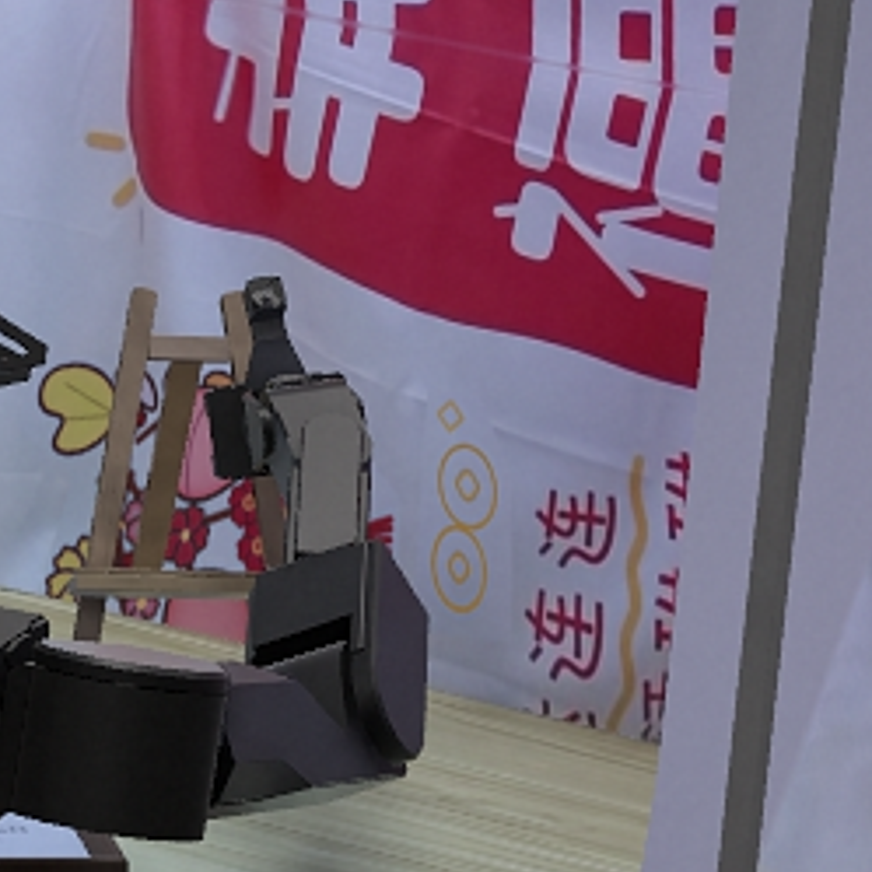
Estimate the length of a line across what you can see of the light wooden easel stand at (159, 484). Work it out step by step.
True size ~ 23.2 cm
Edge pixels: (151, 290), (165, 598)
Size in pixels = sqrt((165 - 151)**2 + (598 - 290)**2) = 308 px
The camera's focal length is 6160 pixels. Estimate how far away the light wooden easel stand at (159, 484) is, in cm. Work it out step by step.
Depth = focal length * true size / size in pixels = 6160 * 23.2 / 308 = 464.0 cm
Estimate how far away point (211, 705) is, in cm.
369.2
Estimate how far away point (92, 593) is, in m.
4.395
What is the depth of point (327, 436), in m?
4.236
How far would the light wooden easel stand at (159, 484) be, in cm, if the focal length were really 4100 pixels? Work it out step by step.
Depth = focal length * true size / size in pixels = 4100 * 23.2 / 308 = 308.8 cm
